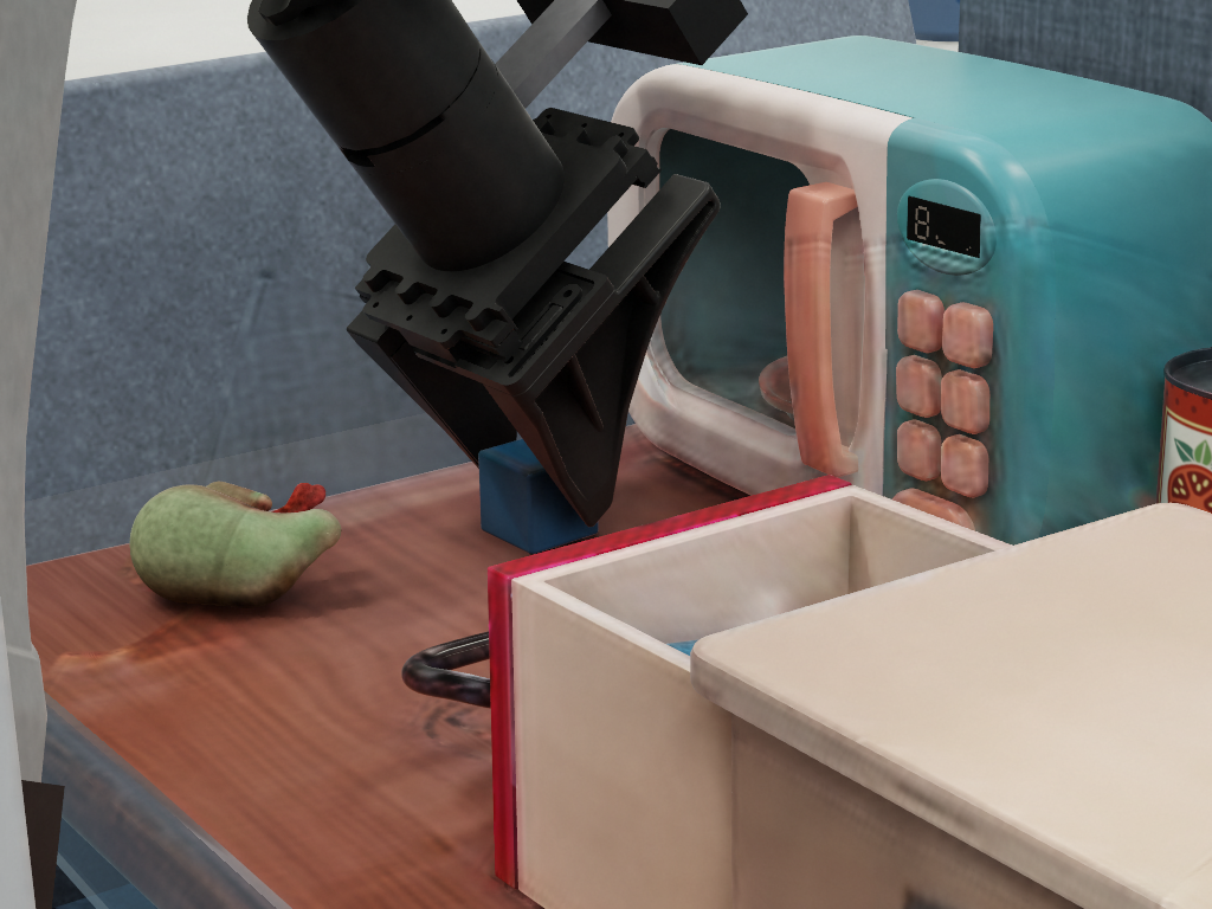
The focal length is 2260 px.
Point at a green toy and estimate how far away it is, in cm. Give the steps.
Position in the image: (212, 528)
Opposite edges: (129, 543), (332, 546)
Span in pixels = sqrt((332 - 129)^2 + (546 - 543)^2) = 203 px
Real span: about 6.7 cm
Distance = focal length * real span / span in pixels = 2260 * 6.7 / 203 = 74.6 cm
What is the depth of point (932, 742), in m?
0.432
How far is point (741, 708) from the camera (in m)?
0.459
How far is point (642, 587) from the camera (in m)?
0.575
